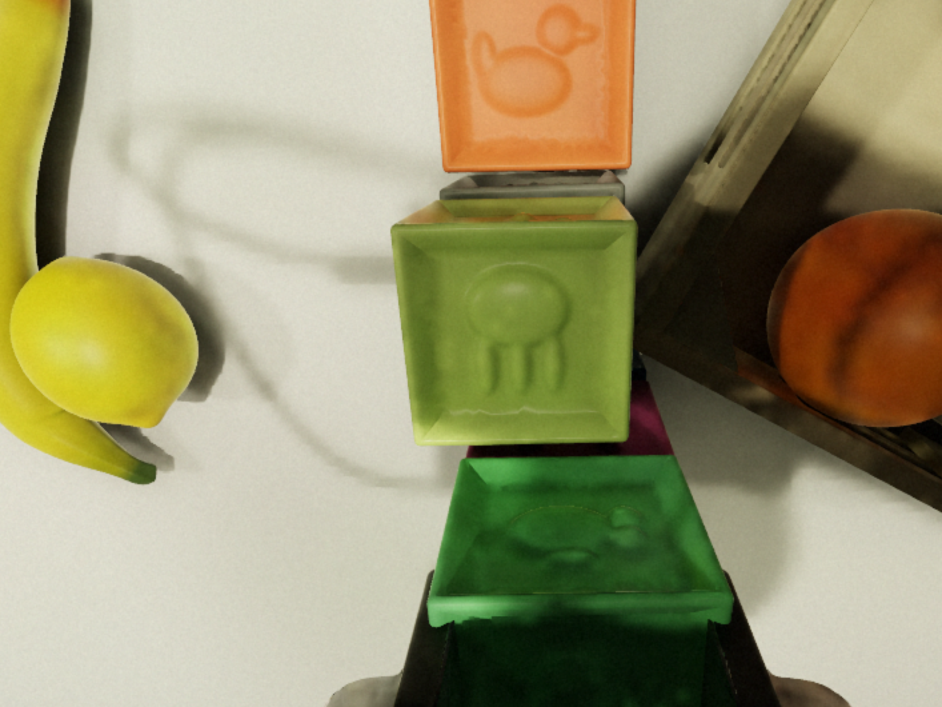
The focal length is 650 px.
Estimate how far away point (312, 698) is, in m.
0.347
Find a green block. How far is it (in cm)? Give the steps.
Pixel: (540, 606)
Edge pixels: (455, 632), (707, 627)
Size in the image = sqrt((707 - 455)^2 + (632 - 627)^2) = 252 px
True size ≈ 4.6 cm
Distance = focal length * true size / size in the image = 650 * 4.6 / 252 = 11.9 cm
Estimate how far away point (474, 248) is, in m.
0.146
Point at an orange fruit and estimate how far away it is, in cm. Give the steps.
Pixel: (914, 314)
Edge pixels: (890, 209), (890, 426)
Size in the image = 426 - 209 = 217 px
True size ≈ 6.6 cm
Distance = focal length * true size / size in the image = 650 * 6.6 / 217 = 19.8 cm
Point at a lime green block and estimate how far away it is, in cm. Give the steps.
Pixel: (498, 331)
Edge pixels: (401, 323), (634, 318)
Size in the image = sqrt((634 - 401)^2 + (323 - 318)^2) = 233 px
True size ≈ 5.3 cm
Distance = focal length * true size / size in the image = 650 * 5.3 / 233 = 14.8 cm
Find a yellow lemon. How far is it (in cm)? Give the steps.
Pixel: (95, 370)
Edge pixels: (67, 410), (137, 270)
Size in the image = sqrt((137 - 67)^2 + (410 - 270)^2) = 157 px
True size ≈ 5.4 cm
Distance = focal length * true size / size in the image = 650 * 5.4 / 157 = 22.4 cm
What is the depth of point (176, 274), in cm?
25.4
